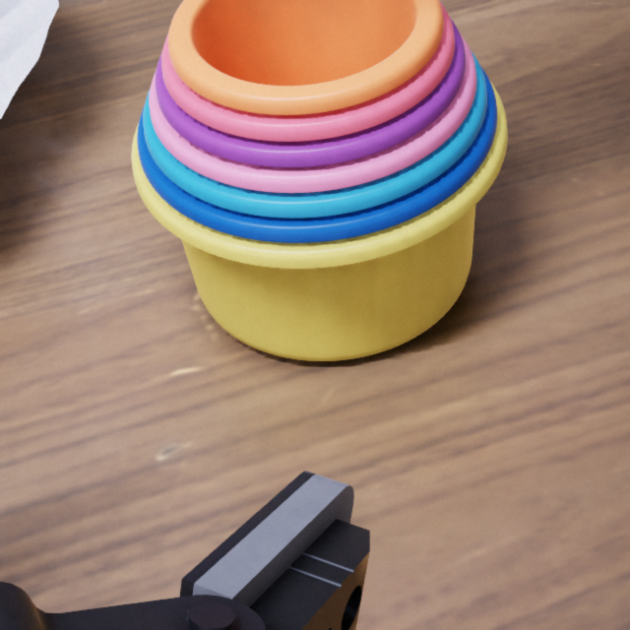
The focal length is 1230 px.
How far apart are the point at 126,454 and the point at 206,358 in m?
0.03

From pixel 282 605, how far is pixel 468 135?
0.14m

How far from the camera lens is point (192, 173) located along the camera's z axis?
261 mm

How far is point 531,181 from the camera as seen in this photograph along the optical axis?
0.33m

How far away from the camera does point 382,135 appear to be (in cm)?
24.9

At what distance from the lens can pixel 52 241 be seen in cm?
33.5

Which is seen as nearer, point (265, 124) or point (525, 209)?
point (265, 124)

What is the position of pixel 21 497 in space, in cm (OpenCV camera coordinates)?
(-6.6, 4.1, 27.6)

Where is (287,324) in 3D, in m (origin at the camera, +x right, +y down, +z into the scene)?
(-0.006, 0.002, 0.282)

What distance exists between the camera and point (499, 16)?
389mm

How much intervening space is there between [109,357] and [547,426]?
107 mm

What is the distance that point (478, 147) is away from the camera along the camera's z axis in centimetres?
26.6

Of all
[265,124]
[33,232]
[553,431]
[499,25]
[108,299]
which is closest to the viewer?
[265,124]

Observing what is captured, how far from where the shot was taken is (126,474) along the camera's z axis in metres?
0.28

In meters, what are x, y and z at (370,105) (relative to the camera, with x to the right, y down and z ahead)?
(0.011, -0.042, 0.248)

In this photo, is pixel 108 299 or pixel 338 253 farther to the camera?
pixel 108 299

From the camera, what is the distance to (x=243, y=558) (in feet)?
0.48

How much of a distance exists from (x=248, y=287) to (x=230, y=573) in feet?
0.46

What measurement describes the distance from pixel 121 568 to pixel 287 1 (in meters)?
0.13

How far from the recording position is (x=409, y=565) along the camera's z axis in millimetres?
254

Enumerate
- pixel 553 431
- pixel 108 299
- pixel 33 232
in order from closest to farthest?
1. pixel 553 431
2. pixel 108 299
3. pixel 33 232

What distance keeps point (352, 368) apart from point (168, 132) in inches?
2.82

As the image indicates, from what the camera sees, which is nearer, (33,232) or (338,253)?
(338,253)
